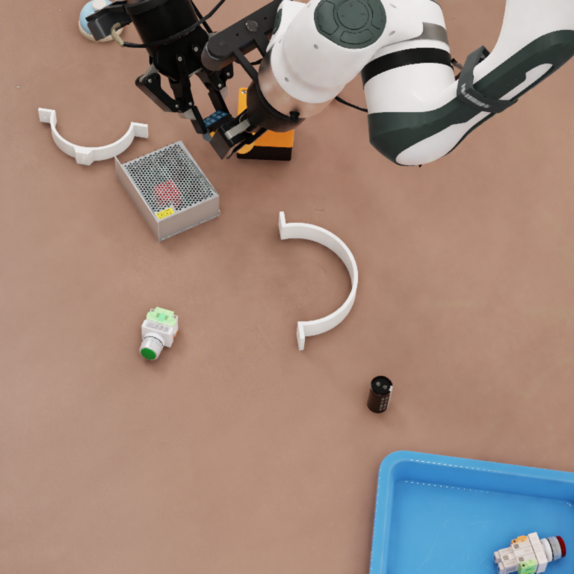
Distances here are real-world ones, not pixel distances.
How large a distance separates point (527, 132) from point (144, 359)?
0.648 m

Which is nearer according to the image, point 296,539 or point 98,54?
point 296,539

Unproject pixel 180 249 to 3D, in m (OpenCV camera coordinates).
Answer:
(-0.140, -0.050, 1.802)

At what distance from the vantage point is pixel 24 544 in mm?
1563

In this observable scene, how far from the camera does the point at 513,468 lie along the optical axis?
1.606 meters

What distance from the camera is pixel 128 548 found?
1.566 meters

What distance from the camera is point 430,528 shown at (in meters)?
1.598

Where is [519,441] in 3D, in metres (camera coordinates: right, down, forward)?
(0.282, 0.188, 1.669)

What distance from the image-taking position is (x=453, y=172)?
1898 mm

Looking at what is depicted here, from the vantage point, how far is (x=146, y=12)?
1.637m

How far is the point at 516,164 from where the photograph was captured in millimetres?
1911

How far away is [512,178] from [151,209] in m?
0.504

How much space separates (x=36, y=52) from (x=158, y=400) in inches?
23.75

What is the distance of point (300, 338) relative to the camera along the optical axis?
1702mm

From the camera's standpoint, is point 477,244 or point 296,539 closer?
point 296,539

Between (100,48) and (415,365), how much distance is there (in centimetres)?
67.6

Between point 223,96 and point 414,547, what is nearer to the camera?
point 414,547
